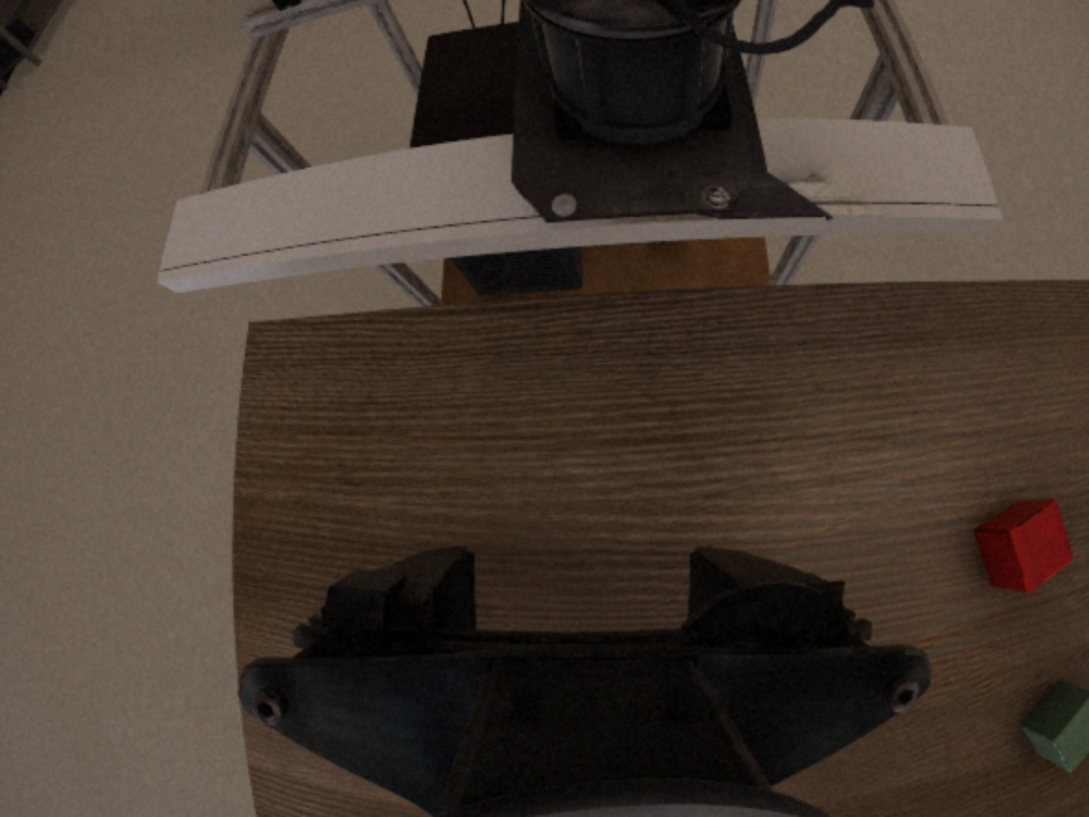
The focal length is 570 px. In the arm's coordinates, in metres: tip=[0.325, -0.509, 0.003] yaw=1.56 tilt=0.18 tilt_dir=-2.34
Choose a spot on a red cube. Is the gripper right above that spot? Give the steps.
Red cube: at (1023, 567)
Where the gripper would land: (606, 554)
Offset right in the picture ≈ 0.170 m
Offset up in the picture ≈ -0.018 m
Picture right, in the arm's axes = (cos(yaw), sin(yaw)) = (cos(1.56), sin(1.56)) = (0.011, 1.000)
Picture up, in the arm's axes = (-sin(yaw), cos(yaw)) = (-1.000, 0.011)
Move = offset right × picture right + offset up × picture up = 0.170 × (0.011, 1.000) + (-0.018) × (-1.000, 0.011) = (0.020, 0.170) m
Target = tip + move = (0.325, -0.509) + (0.020, 0.170) = (0.345, -0.339) m
Length of the move = √(0.020² + 0.170²) = 0.171 m
Lined up (within 0.02 m)? 0.171 ≥ 0.02, so no
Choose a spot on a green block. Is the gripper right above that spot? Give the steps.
Green block: at (1082, 725)
Where the gripper would land: (606, 554)
Offset right in the picture ≈ 0.216 m
Offset up in the picture ≈ -0.102 m
Picture right, in the arm's axes = (cos(yaw), sin(yaw)) = (cos(1.56), sin(1.56)) = (0.011, 1.000)
Picture up, in the arm's axes = (-sin(yaw), cos(yaw)) = (-1.000, 0.011)
Move = offset right × picture right + offset up × picture up = 0.216 × (0.011, 1.000) + (-0.102) × (-1.000, 0.011) = (0.104, 0.215) m
Target = tip + move = (0.325, -0.509) + (0.104, 0.215) = (0.429, -0.294) m
Length of the move = √(0.104² + 0.215²) = 0.239 m
Lined up (within 0.02 m)? 0.239 ≥ 0.02, so no
